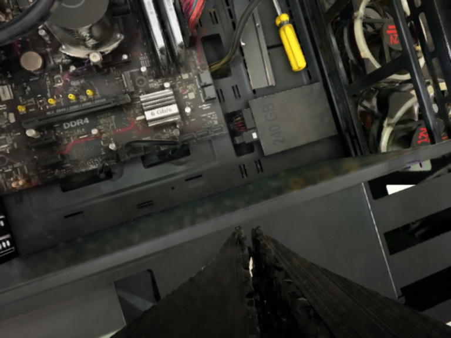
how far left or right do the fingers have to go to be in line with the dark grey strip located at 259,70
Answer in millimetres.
33 mm right

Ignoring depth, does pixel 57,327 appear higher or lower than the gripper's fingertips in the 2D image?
lower

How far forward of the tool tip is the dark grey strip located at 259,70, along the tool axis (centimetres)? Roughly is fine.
27 cm

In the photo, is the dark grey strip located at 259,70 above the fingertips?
yes

